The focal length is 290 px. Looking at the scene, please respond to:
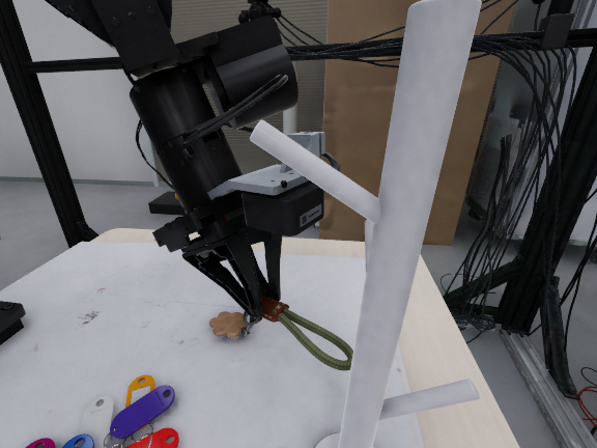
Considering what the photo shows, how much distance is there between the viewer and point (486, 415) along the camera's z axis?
258 mm

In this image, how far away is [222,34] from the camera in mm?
213

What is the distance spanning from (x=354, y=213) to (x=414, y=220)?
1.679 m

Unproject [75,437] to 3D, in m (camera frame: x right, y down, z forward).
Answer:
(-0.163, 0.155, 0.202)

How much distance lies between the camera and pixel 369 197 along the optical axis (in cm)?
10.6

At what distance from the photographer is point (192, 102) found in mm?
216

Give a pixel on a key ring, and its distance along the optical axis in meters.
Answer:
(151,406), 0.226 meters

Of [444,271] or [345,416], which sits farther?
[444,271]

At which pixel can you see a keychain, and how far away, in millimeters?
(234, 323), 307 millimeters

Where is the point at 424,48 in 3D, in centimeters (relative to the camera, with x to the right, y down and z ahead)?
(3.4, -4.8, 8.2)

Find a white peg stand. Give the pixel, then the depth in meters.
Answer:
(418, 174), 0.095 meters

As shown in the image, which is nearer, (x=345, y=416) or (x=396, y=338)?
(x=396, y=338)

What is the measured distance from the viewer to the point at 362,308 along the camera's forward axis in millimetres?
128

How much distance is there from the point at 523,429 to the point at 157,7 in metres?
1.203

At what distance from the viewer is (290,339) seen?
301 millimetres

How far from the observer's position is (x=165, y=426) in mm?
220

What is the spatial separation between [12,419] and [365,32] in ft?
5.390

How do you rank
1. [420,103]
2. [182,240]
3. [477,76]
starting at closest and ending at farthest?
[420,103] → [182,240] → [477,76]

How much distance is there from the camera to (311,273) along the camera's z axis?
16.16 inches

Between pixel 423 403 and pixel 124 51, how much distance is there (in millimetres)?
259
